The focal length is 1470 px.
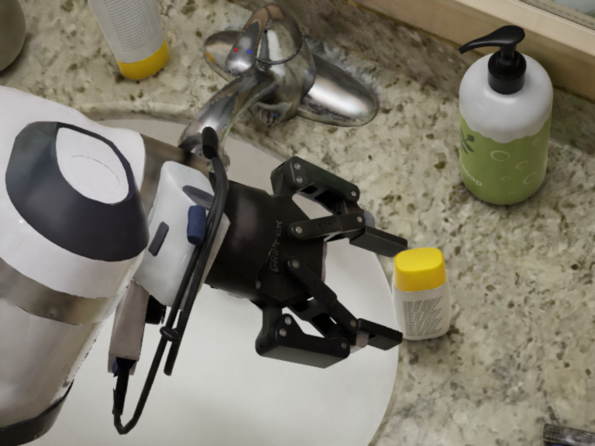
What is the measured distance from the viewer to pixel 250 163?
4.130 feet

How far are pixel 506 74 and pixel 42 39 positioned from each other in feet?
1.433

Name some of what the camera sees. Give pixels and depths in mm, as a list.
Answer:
- green soap bottle [497, 121]: 1032 mm
- tap [267, 24]: 1090 mm

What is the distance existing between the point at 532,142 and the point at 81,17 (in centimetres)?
42.5

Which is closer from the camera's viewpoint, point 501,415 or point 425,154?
point 501,415

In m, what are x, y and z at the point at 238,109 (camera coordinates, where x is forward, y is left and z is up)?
(1.110, 0.045, 0.086)

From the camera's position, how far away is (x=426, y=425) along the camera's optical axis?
3.472ft

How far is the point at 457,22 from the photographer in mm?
1087

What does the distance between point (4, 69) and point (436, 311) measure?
0.445 metres

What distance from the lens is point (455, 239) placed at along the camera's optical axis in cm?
112.5

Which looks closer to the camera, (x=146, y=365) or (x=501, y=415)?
(x=501, y=415)

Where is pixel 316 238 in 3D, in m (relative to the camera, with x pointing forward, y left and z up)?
(0.992, -0.013, -0.011)

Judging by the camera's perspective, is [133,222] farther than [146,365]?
No

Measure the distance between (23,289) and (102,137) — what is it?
0.370 ft

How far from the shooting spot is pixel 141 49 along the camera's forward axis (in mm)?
1189

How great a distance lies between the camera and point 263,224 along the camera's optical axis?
93.9 centimetres

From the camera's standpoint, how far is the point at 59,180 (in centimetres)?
79.0

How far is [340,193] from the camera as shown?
1.014m
